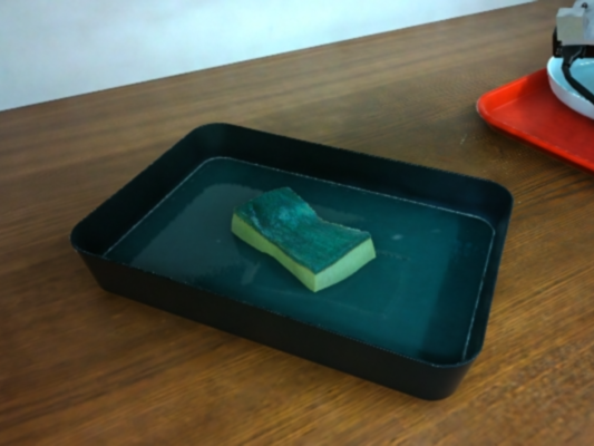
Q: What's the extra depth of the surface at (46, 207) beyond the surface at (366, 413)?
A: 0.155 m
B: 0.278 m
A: A
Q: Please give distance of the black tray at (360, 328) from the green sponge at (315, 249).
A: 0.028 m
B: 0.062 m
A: B
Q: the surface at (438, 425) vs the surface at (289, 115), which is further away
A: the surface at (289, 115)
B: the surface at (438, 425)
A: A
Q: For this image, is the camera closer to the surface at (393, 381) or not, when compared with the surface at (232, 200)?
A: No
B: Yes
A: B
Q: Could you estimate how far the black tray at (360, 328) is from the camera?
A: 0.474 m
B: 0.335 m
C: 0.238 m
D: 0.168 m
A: B
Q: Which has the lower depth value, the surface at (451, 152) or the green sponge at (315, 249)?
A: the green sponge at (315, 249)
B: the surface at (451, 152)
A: A
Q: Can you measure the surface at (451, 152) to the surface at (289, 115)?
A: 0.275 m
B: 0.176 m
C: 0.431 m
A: B
